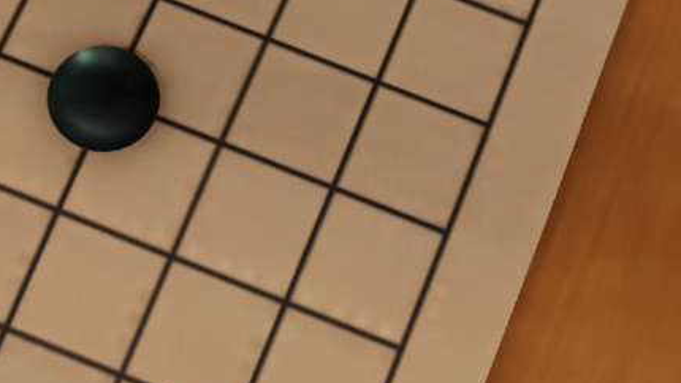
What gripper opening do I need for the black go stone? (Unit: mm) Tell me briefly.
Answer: Best guess: 21 millimeters.
